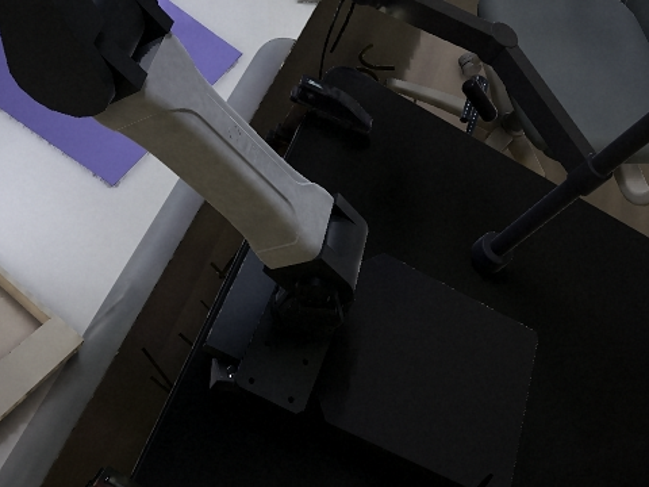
Compute the depth of the surface at (433, 15) in camera coordinates. Answer in centimeters. Tell me briefly.
Answer: About 76.2 cm.
What's the range from the camera to the surface at (350, 325)? Answer in centimeters. Tell me briefly.
Answer: 76.1 cm or so.
What's the distance from my viewpoint to the surface at (409, 140)? Answer in centimeters. Tell me briefly.
Answer: 96.0 cm from the camera.
Give me the depth of the surface at (223, 479). Answer in centimeters. Answer in a sentence.
Answer: It's roughly 69.2 cm from the lens.
How far away from the viewer does the surface at (511, 268) sit? Answer in centimeters. Tell me briefly.
Answer: 92.9 cm from the camera.
